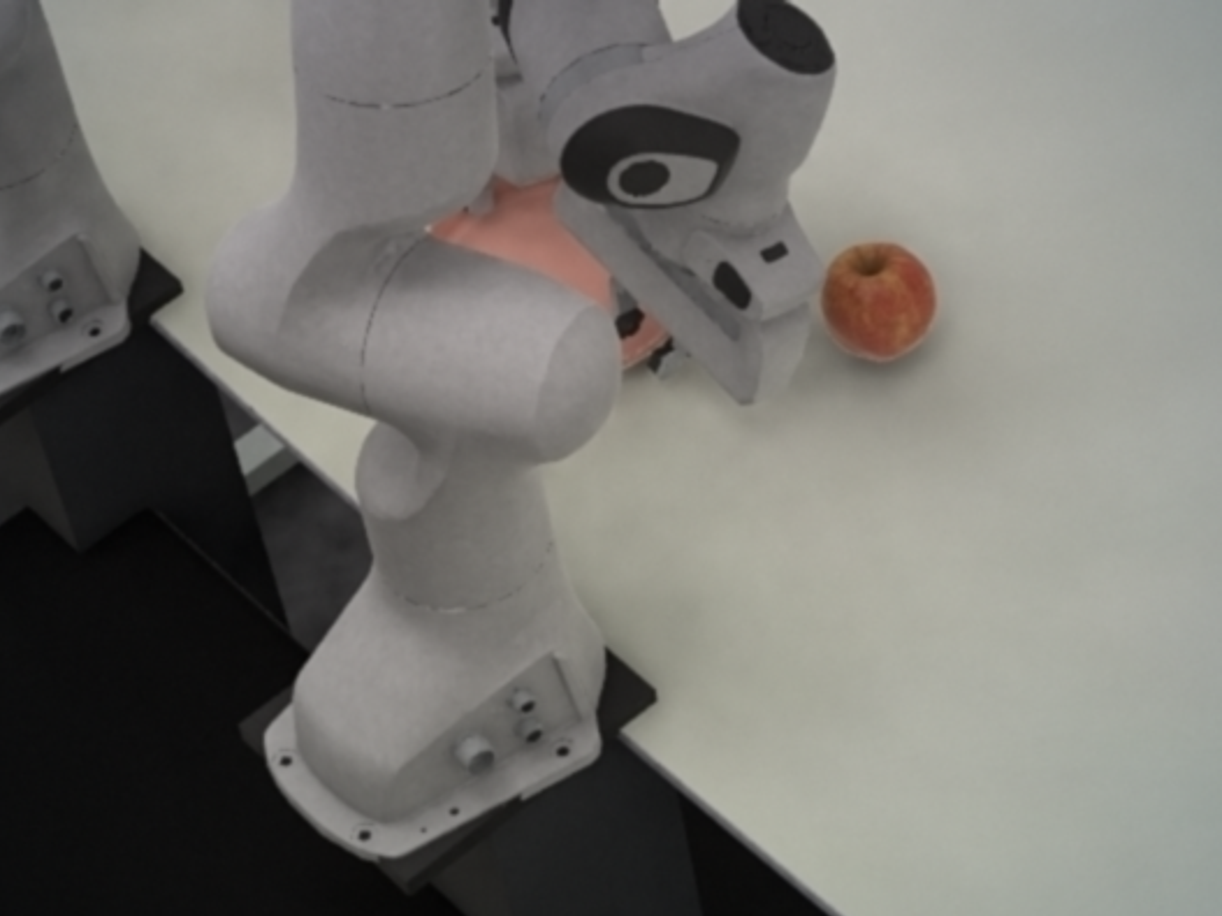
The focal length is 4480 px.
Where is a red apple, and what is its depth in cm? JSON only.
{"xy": [886, 281], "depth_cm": 290.1}
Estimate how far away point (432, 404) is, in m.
2.515
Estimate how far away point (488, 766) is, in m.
2.732
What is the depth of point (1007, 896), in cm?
267.5
